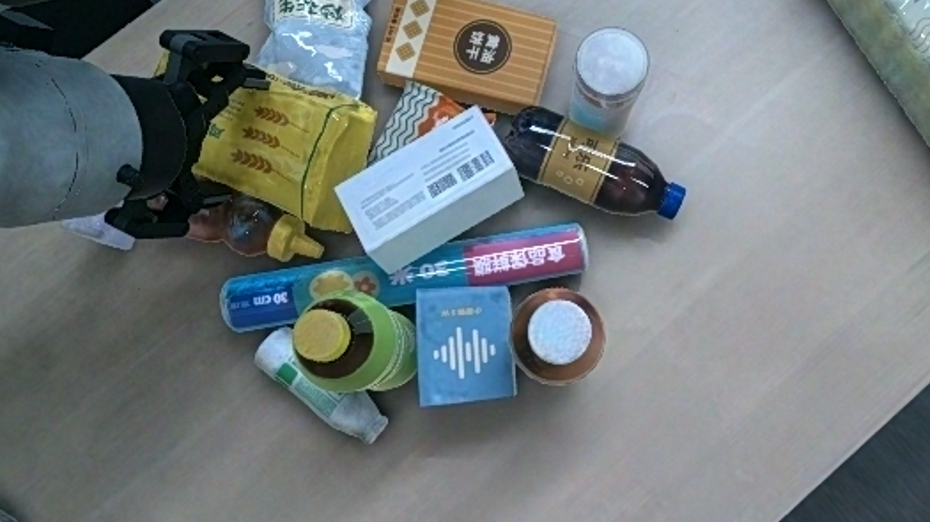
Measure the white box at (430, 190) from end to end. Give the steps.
Real size ≈ 12.5 cm
Endpoints: (356, 234), (503, 148)
Apparent size = sqrt((503 - 356)^2 + (234 - 148)^2) = 170 px
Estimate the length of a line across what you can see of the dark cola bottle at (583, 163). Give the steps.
Real size ≈ 13.7 cm
Endpoints: (510, 132), (664, 198)
Apparent size = sqrt((664 - 510)^2 + (198 - 132)^2) = 168 px
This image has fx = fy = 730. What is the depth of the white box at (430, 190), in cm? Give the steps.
Distance from the camera = focal length * real size / apparent size = 730 * 12.5 / 170 = 53.7 cm
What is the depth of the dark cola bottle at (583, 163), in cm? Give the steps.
Distance from the camera = focal length * real size / apparent size = 730 * 13.7 / 168 = 59.5 cm
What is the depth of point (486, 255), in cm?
58.4
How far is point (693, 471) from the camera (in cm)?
59.6
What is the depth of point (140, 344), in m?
0.619
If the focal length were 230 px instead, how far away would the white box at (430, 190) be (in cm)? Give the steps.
Distance from the camera = focal length * real size / apparent size = 230 * 12.5 / 170 = 16.9 cm
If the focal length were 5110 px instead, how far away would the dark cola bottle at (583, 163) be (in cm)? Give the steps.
Distance from the camera = focal length * real size / apparent size = 5110 * 13.7 / 168 = 416.7 cm
